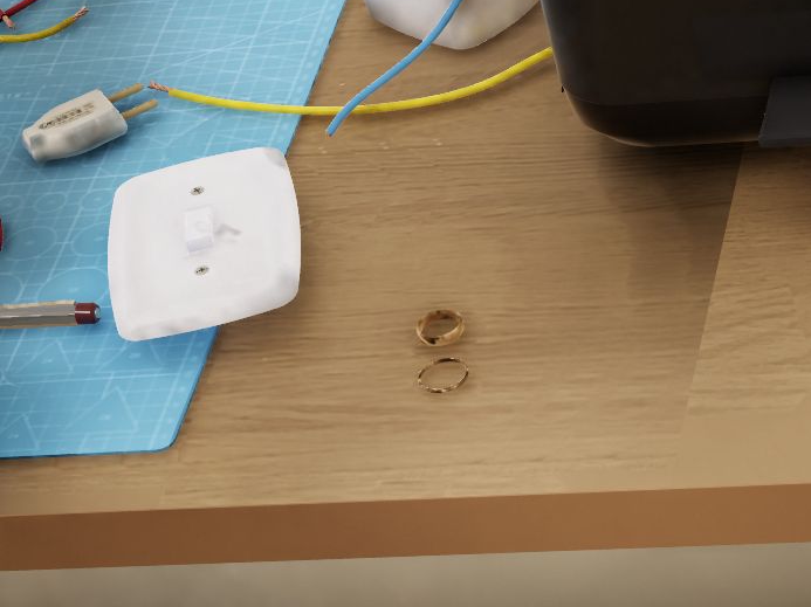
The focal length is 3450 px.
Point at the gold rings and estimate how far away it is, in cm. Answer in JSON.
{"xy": [440, 340], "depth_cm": 142.6}
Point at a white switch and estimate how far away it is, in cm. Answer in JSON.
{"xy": [179, 214], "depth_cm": 150.0}
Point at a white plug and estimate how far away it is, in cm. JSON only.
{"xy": [84, 125], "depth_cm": 160.2}
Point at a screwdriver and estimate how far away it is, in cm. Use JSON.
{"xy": [68, 314], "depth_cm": 148.9}
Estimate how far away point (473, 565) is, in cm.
221.8
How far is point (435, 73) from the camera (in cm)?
160.2
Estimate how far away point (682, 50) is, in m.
1.443
